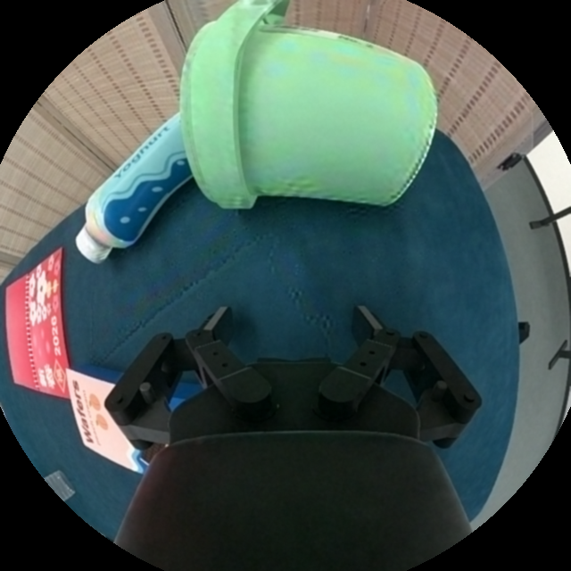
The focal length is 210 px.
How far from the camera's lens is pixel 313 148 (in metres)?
0.086

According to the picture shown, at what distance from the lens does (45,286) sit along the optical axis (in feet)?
0.565

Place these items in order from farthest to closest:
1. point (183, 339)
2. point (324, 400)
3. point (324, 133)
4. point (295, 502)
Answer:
point (183, 339) → point (324, 133) → point (324, 400) → point (295, 502)

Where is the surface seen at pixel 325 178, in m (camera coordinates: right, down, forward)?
(0.022, -0.058, 0.106)

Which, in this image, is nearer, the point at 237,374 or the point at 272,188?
the point at 237,374

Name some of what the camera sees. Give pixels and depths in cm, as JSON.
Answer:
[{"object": "red calendar", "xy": [46, 302], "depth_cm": 16.9}, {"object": "green bucket", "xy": [279, 92], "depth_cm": 6.5}]

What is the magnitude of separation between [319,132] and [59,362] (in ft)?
1.231

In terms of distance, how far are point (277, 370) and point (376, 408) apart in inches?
1.54

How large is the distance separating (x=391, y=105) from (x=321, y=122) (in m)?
0.037

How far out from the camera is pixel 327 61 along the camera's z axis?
5.6cm

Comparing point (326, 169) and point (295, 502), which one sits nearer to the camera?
point (295, 502)

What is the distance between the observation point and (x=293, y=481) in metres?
0.018

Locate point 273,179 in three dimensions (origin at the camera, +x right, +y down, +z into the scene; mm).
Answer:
(-7, -58, 108)

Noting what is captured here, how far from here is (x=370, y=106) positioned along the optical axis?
6.8cm

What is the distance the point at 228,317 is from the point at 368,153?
0.128 m

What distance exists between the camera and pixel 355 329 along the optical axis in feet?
0.452

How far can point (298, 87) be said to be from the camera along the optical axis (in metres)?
0.063

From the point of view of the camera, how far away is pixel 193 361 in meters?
0.100
